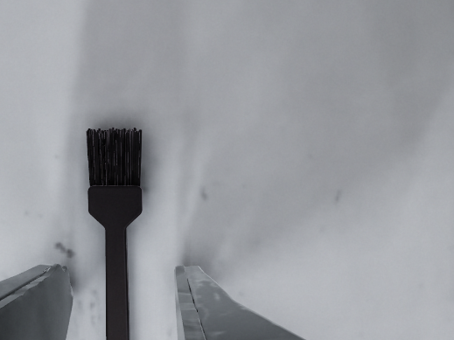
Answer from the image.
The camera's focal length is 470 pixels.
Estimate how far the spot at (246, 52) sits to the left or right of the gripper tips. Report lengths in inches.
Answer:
Right 1.1 in.
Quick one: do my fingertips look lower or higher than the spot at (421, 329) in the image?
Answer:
Higher.
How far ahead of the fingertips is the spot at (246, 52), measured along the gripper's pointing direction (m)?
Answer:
0.032 m.
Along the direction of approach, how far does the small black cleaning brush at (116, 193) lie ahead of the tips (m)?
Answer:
0.011 m.
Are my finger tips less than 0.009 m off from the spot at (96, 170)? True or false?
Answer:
False.
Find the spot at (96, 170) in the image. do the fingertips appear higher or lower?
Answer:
Lower.
